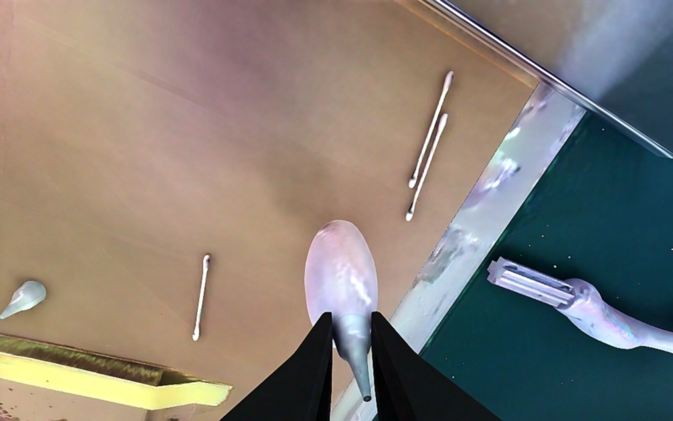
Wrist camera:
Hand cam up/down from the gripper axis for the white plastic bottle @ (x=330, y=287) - up
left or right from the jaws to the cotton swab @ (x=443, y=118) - right
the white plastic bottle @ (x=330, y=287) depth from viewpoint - 11 centimetres
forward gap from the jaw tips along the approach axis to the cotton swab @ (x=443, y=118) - 10 centimetres
